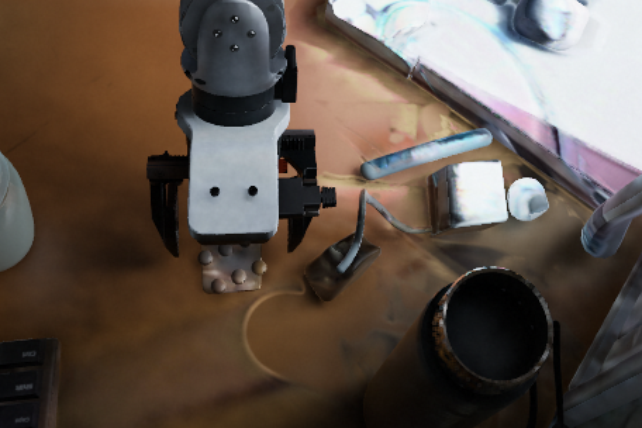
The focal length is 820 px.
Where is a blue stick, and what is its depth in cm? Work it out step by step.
Pixel: (456, 145)
Endpoints: (360, 173), (490, 133)
Size in the image = √((490 − 360)² + (173 − 133)²) = 136 px
Real size ≈ 10.7 cm
Distance from the camera = focal length × real size / size in the image = 820 × 10.7 / 136 = 64.5 cm
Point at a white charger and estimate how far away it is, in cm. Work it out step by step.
Pixel: (472, 189)
Endpoints: (428, 202), (503, 192)
Size in the image = √((503 − 428)² + (202 − 192)²) = 76 px
Real size ≈ 5.6 cm
Distance from the camera = focal length × real size / size in the image = 820 × 5.6 / 76 = 60.4 cm
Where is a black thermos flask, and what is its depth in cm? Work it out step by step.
Pixel: (432, 370)
Endpoints: (409, 329), (511, 403)
Size in the image = √((511 − 409)² + (403 − 329)²) = 126 px
Real size ≈ 5.8 cm
Distance from the camera = focal length × real size / size in the image = 820 × 5.8 / 126 = 37.7 cm
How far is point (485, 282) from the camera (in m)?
0.389
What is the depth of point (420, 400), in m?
0.403
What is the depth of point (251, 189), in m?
0.442
